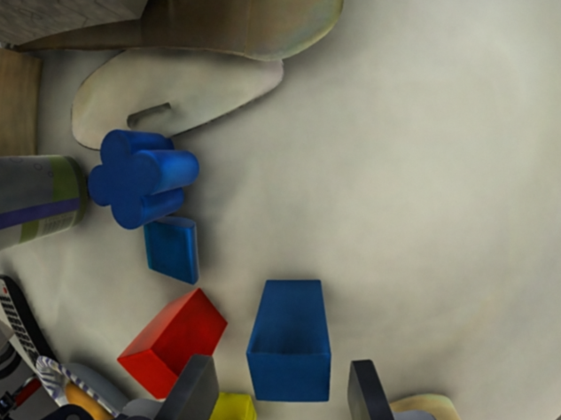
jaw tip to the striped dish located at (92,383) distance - 20.8 cm.
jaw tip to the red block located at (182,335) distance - 5.2 cm.
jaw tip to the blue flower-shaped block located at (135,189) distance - 9.4 cm.
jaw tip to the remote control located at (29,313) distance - 29.6 cm.
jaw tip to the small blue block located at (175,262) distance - 7.4 cm.
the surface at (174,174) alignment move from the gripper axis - Left by 4.6 cm; up by 7.7 cm.
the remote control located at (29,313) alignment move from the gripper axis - Left by 28.2 cm; down by 6.1 cm.
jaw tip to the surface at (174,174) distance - 9.3 cm.
